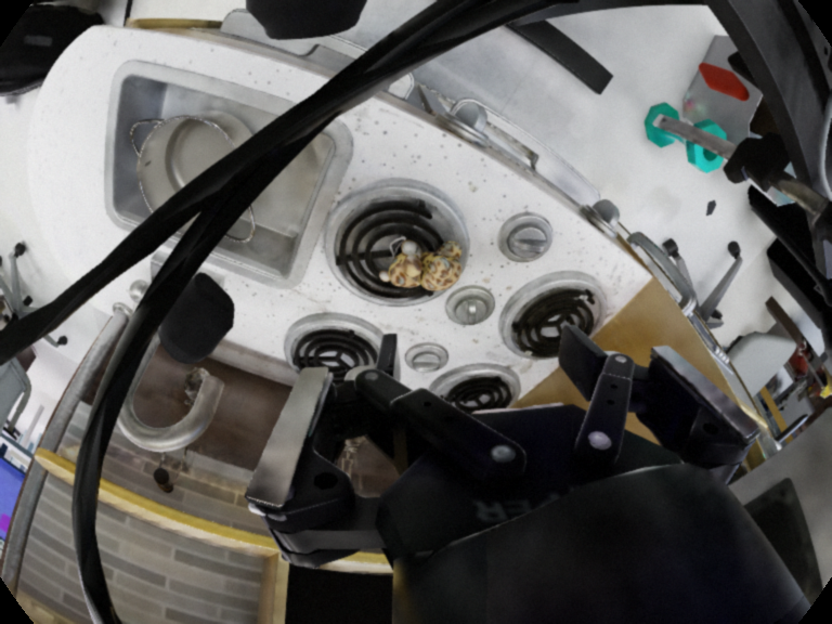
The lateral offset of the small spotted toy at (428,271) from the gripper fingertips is 2.2 centimeters left.
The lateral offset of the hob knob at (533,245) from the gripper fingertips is 7.3 centimeters right.
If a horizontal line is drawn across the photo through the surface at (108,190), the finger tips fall below it.
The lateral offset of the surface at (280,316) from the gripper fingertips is 18.6 centimeters left.
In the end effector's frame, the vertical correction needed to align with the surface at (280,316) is 6.1 centimeters down.
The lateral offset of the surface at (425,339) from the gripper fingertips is 2.0 centimeters left.
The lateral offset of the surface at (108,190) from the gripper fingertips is 35.4 centimeters left.
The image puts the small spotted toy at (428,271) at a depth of 25.9 centimeters.
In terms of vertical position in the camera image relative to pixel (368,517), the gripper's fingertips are further up.
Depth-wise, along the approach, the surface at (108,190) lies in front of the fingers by 11.2 centimeters.
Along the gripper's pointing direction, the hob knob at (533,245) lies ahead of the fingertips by 13.2 centimeters.
